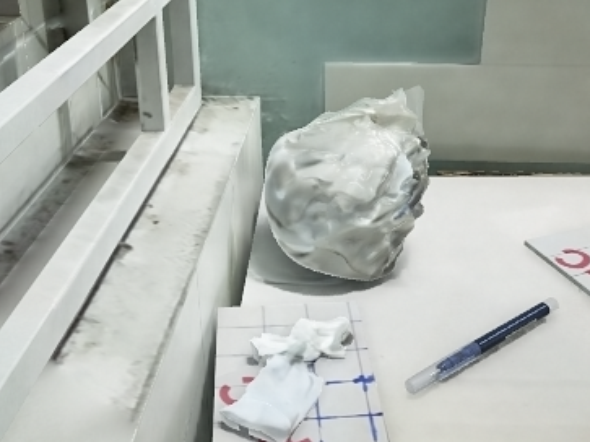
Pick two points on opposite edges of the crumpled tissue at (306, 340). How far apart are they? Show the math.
True size ~ 7.1 cm
Edge pixels: (250, 343), (354, 339)
Size in the image = sqrt((354 - 250)**2 + (343 - 339)**2) = 104 px
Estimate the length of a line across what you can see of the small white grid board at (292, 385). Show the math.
True size ~ 10.0 cm
Edge pixels: (214, 390), (375, 381)
Size in the image = sqrt((375 - 214)**2 + (390 - 381)**2) = 161 px
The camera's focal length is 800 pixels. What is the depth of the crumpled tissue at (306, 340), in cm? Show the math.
Depth = focal length * true size / size in the image = 800 * 7.1 / 104 = 54.6 cm
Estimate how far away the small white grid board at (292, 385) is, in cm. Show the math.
Depth = focal length * true size / size in the image = 800 * 10.0 / 161 = 49.7 cm
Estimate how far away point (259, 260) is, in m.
0.642
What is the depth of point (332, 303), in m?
0.576
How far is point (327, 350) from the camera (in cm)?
52.0
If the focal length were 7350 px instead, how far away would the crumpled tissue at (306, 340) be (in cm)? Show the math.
Depth = focal length * true size / size in the image = 7350 * 7.1 / 104 = 501.8 cm
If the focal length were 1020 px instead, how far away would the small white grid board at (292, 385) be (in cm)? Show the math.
Depth = focal length * true size / size in the image = 1020 * 10.0 / 161 = 63.4 cm
